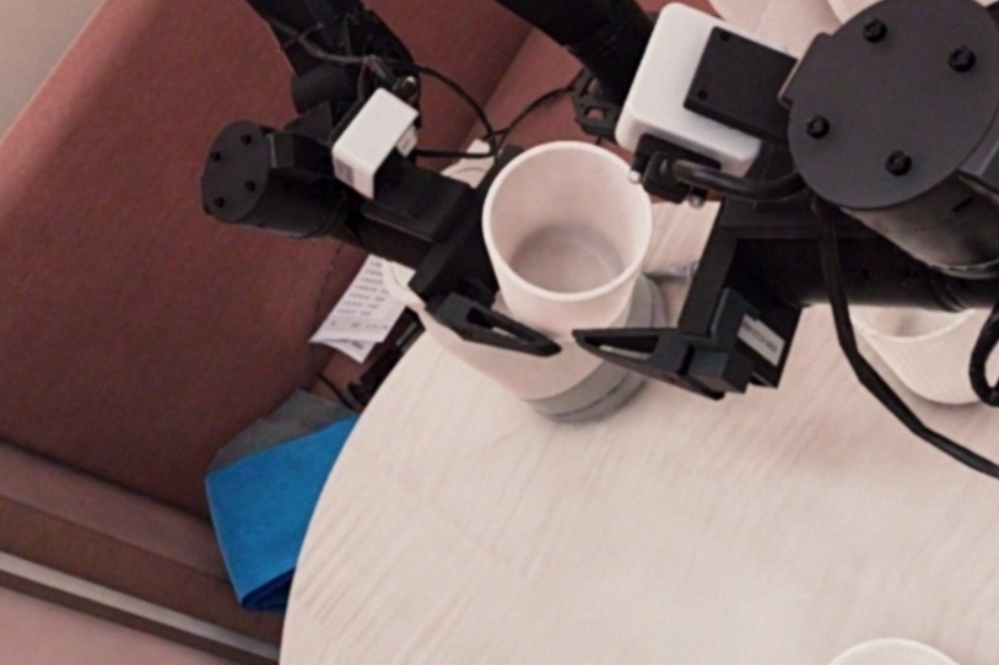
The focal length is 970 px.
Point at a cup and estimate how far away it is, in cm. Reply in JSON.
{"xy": [559, 281], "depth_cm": 52.0}
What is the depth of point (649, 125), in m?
0.28
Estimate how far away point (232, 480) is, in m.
1.30
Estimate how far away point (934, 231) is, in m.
0.24
